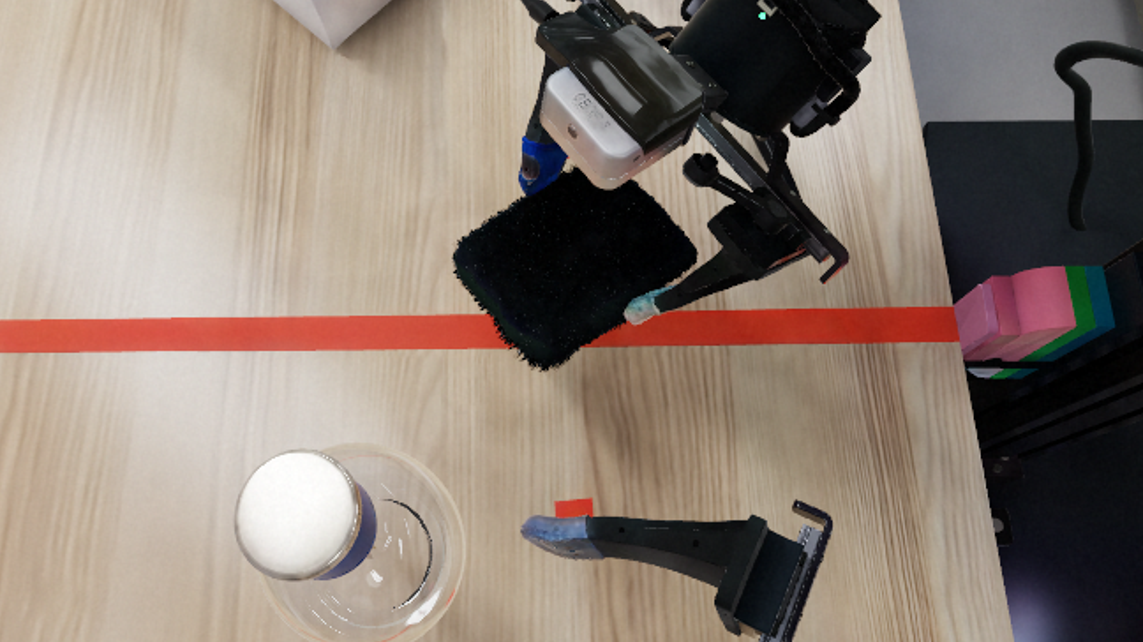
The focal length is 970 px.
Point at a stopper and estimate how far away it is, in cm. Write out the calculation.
Pixel: (288, 521)
Edge pixels: (255, 568), (350, 473)
Span in the image = sqrt((350 - 255)**2 + (568 - 473)**2) = 134 px
Real span ~ 4.7 cm
Distance = focal length * real span / span in the image = 970 * 4.7 / 134 = 34.0 cm
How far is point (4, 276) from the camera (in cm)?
56.8
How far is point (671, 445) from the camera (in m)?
0.51
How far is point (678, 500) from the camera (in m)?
0.50
